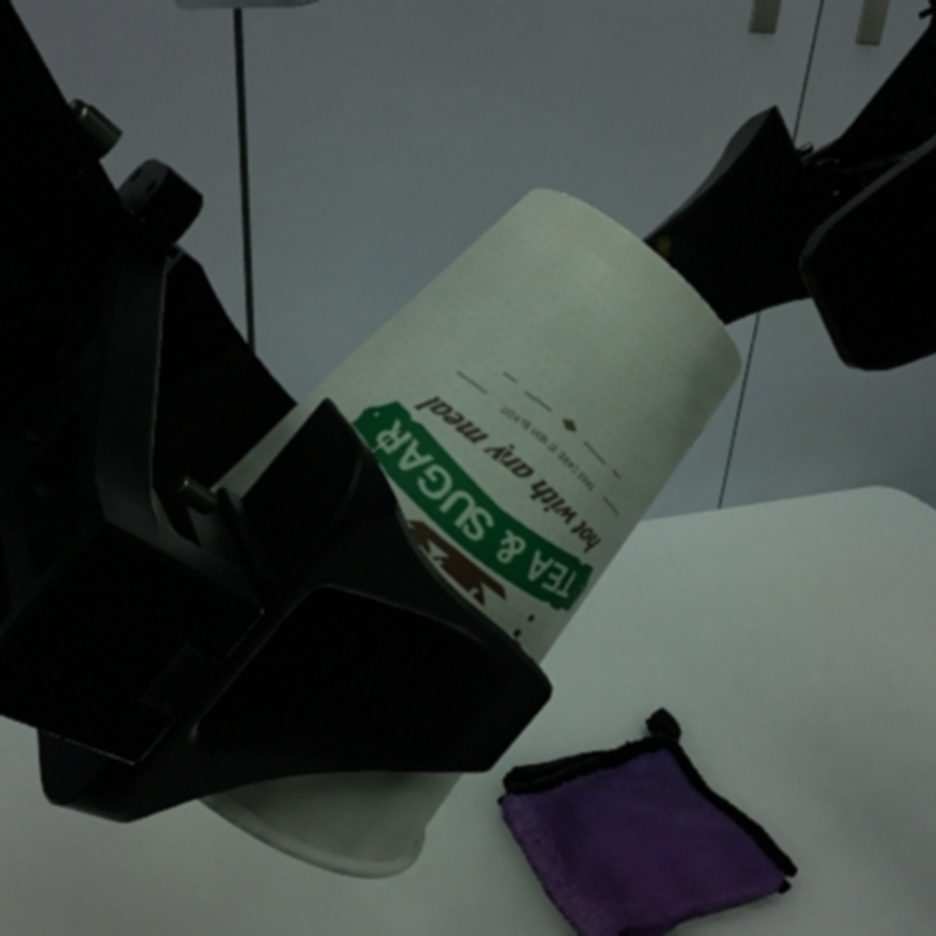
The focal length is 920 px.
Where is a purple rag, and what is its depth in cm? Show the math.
Position in the image: (636, 835)
Endpoints: (611, 749), (681, 924)
Size in pixels = √((681 - 611)² + (924 - 749)²) = 188 px
True size ≈ 9.9 cm
Distance = focal length · true size / size in pixels = 920 · 9.9 / 188 = 48.4 cm
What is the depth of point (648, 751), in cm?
50.5
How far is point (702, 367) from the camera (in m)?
0.168
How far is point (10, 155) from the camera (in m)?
0.115
